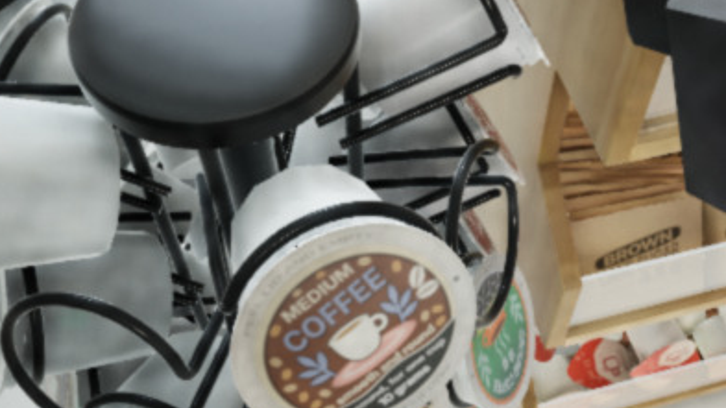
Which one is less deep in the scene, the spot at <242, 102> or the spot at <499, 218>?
spot at <242, 102>
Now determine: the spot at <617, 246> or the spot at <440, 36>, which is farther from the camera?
spot at <617, 246>
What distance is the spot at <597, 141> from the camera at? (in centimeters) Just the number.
25.7
